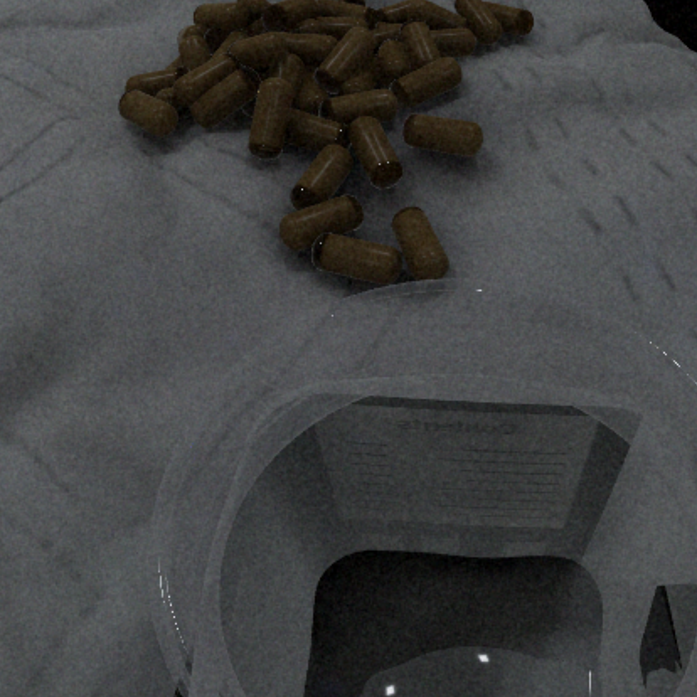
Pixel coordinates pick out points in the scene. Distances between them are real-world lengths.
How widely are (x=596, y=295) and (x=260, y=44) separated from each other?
0.140 meters

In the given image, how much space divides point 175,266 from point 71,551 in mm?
90

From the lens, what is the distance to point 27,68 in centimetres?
27.0

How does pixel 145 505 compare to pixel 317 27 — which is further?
pixel 317 27

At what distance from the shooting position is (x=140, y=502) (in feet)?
0.594

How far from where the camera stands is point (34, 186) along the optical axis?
217 mm

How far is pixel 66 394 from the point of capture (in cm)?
19.7

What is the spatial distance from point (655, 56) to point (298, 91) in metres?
0.151

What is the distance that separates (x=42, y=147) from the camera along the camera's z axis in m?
0.229

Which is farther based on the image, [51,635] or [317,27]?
[317,27]

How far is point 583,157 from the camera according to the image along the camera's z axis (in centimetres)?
23.4

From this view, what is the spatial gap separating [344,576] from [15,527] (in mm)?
78

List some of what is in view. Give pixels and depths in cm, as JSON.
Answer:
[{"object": "jar", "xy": [443, 388], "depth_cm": 11.3}]

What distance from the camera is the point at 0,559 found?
0.538 feet

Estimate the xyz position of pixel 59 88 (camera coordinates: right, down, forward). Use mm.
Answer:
(-114, -94, 265)

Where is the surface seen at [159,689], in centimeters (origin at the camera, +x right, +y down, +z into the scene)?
(-4.2, 7.6, 15.4)

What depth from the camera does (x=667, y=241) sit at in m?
0.206

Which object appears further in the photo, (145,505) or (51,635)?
(145,505)
